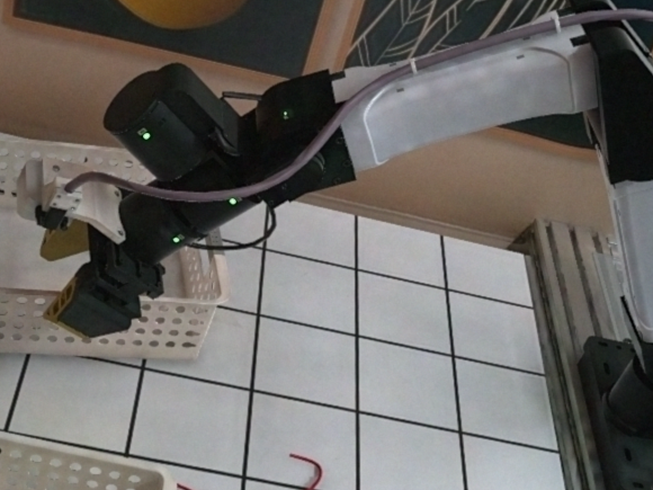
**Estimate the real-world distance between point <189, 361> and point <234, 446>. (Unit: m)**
0.102 m

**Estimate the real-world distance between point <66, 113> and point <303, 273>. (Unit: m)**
0.332 m

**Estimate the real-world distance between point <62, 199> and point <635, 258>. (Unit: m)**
0.459 m

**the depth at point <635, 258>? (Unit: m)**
I'd estimate 0.917 m.

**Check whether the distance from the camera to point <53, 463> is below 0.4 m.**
No.

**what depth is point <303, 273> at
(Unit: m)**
About 1.150 m.

